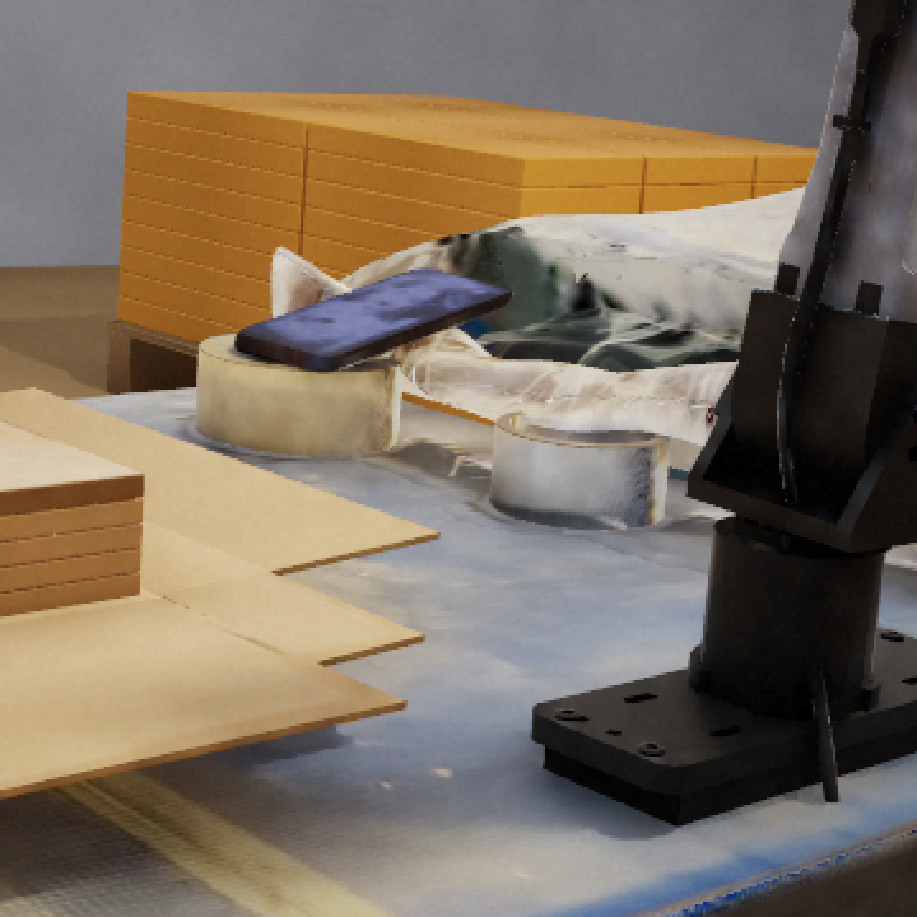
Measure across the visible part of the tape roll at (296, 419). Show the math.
Actual size ≈ 11.4 cm
Edges: (196, 386), (399, 414)
Apparent size = sqrt((399 - 196)^2 + (414 - 386)^2) = 205 px
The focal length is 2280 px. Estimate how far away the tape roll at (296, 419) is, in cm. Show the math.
Depth = focal length * actual size / apparent size = 2280 * 11.4 / 205 = 126.8 cm
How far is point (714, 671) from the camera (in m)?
0.814
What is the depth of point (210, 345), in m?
1.279
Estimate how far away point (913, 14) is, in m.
0.777
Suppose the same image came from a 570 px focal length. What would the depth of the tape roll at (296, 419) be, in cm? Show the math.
Depth = focal length * actual size / apparent size = 570 * 11.4 / 205 = 31.7 cm
